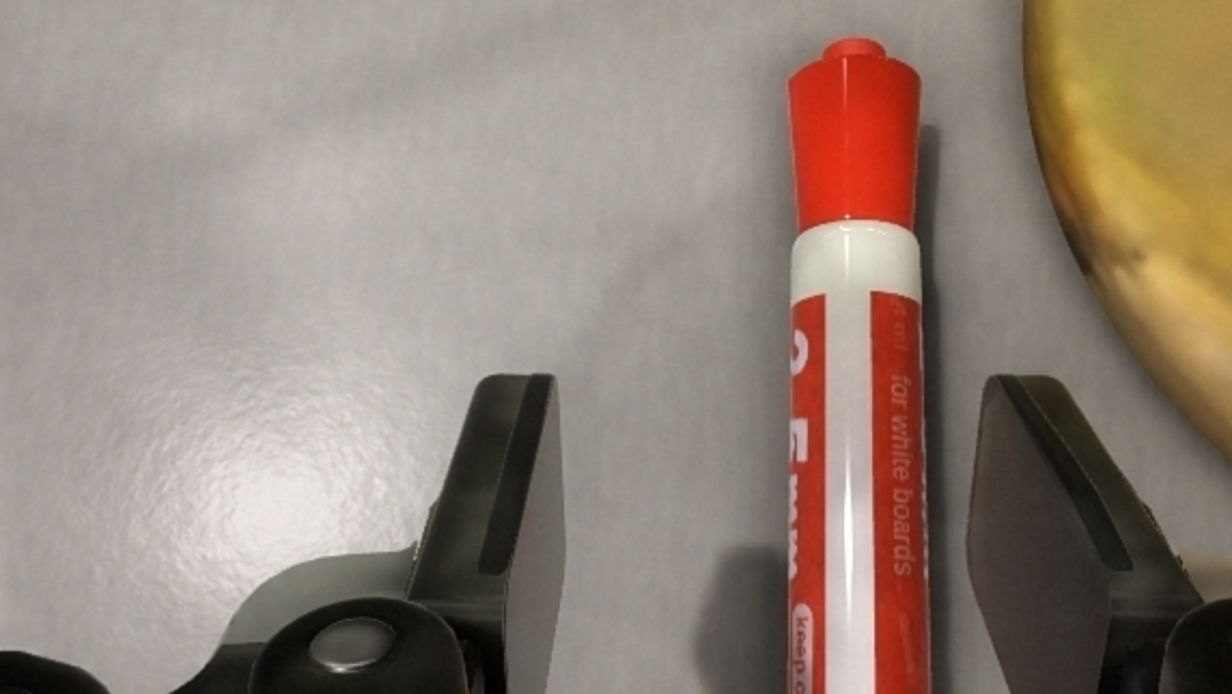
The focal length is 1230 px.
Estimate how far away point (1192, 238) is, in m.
0.16
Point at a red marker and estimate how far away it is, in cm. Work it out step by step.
Pixel: (877, 412)
Edges: (788, 560), (928, 560)
Span in the image = 928 - 788 = 140 px
True span ≈ 1.7 cm
Depth = focal length · true span / span in the image = 1230 · 1.7 / 140 = 14.9 cm
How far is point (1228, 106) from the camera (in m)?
0.17
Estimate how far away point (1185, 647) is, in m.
0.07
